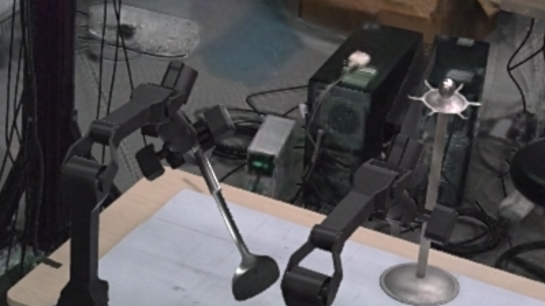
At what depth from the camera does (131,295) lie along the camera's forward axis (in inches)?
170.47

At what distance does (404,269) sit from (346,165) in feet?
4.337

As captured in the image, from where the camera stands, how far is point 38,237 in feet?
18.519

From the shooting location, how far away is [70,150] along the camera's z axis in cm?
396.7

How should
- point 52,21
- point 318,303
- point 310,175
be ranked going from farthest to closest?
point 310,175 → point 52,21 → point 318,303

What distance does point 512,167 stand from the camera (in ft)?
17.487

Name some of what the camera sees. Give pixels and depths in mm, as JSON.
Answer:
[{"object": "silver utensil stand", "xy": [422, 293], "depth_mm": 4384}, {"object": "spatula", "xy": [250, 284], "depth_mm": 4201}]

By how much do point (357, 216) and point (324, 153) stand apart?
82.03 inches

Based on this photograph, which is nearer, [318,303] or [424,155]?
[318,303]

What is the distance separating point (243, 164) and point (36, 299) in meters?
1.819

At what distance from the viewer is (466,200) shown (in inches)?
237.36

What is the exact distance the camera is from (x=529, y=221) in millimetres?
5954

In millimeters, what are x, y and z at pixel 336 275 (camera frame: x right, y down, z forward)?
(101, 192, 3710)

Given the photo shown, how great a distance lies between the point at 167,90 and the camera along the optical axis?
4.131 meters

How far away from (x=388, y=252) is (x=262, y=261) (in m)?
0.415

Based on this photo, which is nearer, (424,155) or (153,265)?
(153,265)

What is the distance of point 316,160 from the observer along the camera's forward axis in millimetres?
5849

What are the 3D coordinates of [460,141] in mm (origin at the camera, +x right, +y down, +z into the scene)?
(470, -29, 5882)
